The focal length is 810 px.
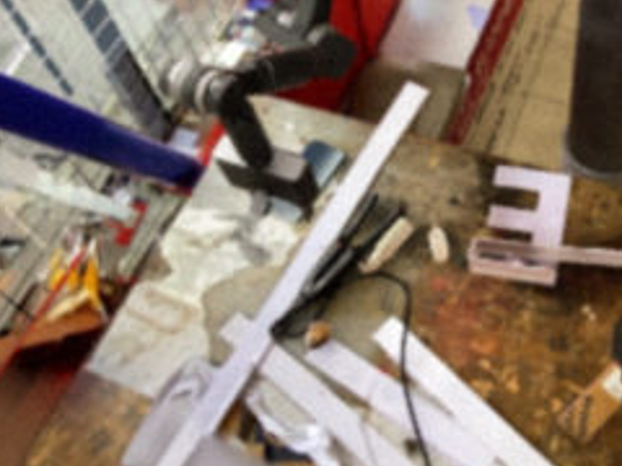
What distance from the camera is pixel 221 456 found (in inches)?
49.59

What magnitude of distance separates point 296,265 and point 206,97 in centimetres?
41.9

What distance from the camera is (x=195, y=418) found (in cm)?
129.7

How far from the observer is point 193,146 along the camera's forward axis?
64.50 inches

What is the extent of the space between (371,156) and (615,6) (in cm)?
51.2

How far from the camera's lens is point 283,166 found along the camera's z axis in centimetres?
116.9

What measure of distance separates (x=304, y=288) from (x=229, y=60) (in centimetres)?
58.3

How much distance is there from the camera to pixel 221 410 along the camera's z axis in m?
1.299

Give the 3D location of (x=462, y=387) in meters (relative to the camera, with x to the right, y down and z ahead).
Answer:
(0.229, 0.229, 1.231)

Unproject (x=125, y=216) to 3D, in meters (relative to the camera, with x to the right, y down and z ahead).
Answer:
(-0.329, -0.036, 1.548)

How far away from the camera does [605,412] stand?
45.89 inches

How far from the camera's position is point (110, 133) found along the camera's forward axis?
52.02 inches

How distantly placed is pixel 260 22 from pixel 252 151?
317 mm

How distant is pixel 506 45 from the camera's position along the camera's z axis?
2337mm

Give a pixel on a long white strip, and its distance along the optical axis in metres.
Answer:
(529, 464), 1.154 metres
